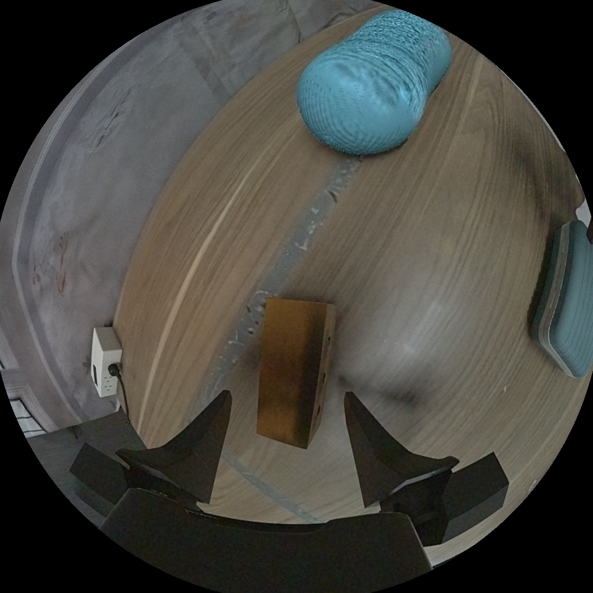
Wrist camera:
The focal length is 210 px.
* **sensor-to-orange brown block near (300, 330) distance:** 126 millimeters
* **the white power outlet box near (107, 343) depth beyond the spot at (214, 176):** 46 millimeters
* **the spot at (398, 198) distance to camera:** 145 millimeters
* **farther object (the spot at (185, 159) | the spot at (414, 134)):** The spot at (185, 159)
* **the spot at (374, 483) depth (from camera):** 66 millimeters
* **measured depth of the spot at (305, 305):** 126 millimeters
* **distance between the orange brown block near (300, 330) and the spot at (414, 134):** 210 millimeters
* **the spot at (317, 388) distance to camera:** 122 millimeters
